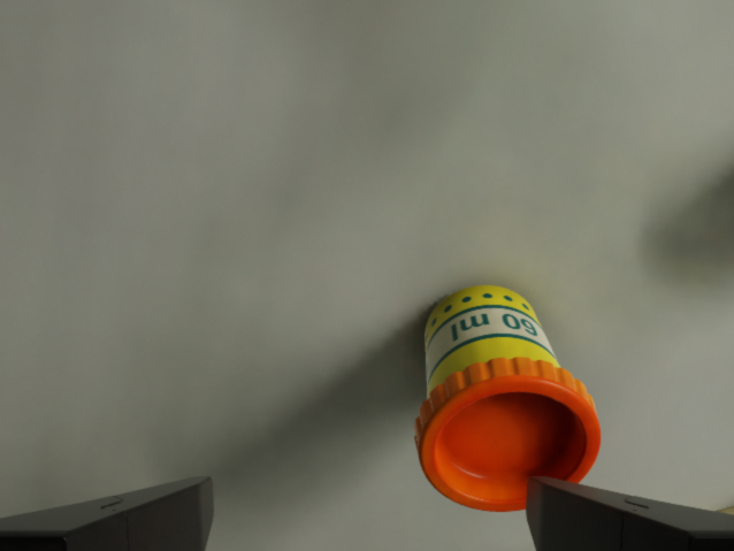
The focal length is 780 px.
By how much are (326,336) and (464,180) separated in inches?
2.80

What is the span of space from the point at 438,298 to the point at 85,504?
0.141 meters

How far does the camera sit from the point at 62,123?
22.1cm

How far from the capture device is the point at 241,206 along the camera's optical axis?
0.773 feet

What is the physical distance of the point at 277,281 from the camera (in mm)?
250

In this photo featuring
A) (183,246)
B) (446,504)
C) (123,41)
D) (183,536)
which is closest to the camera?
(183,536)

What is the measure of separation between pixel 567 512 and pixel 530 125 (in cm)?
11.3

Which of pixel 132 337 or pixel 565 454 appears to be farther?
pixel 132 337

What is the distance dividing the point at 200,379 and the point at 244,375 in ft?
0.050

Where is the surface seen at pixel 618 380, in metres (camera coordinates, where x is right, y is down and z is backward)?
(0.088, 0.036, -0.274)

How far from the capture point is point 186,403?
0.905 ft

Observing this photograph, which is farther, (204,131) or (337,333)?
(337,333)

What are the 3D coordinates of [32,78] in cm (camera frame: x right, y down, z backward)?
(-9.2, -5.4, -21.4)

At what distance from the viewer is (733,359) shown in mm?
270

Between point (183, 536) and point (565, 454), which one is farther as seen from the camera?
point (565, 454)

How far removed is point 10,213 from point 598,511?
0.612 ft

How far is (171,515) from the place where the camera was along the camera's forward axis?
0.153m

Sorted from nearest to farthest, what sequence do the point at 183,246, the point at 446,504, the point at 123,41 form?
the point at 123,41, the point at 183,246, the point at 446,504

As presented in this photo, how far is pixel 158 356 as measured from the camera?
0.869ft

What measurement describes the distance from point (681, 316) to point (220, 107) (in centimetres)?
16.3

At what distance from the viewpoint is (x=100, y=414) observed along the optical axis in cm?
27.8

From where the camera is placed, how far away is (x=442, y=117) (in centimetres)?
22.2

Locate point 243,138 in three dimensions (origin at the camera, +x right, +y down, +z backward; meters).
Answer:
(-0.036, -0.039, -0.224)
